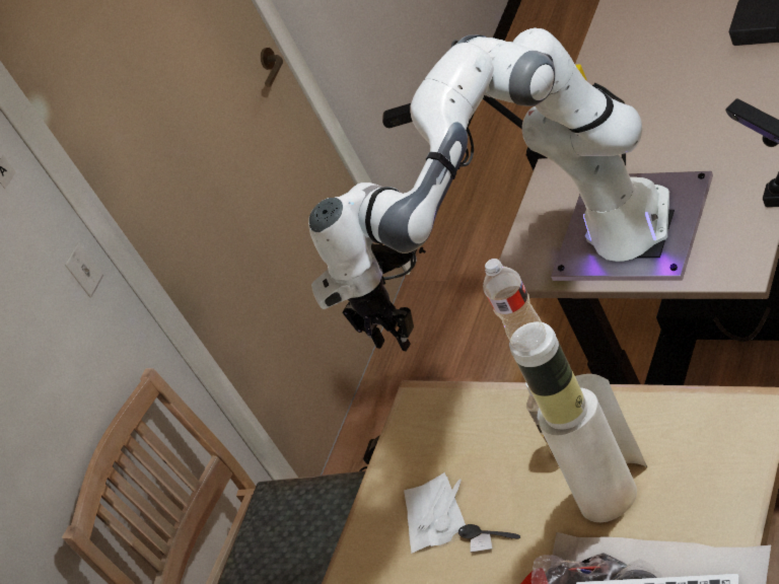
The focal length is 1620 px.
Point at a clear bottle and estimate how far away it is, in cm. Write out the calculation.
Pixel: (512, 292)
Opposite edges: (497, 315), (529, 300)
Apparent span = sqrt((529 - 497)^2 + (315 - 300)^2) = 35 px
Physical span ≈ 6.2 cm
Distance from the camera = focal length * physical span / apparent span = 1620 * 6.2 / 35 = 287.0 cm
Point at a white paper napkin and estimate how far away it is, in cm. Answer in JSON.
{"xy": [427, 495], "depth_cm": 340.0}
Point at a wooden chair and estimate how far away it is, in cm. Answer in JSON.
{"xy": [203, 500], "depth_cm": 399.4}
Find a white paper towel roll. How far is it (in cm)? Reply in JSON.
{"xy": [585, 452], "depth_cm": 303.8}
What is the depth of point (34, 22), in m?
3.605
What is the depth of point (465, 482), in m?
3.387
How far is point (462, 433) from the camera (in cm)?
348.2
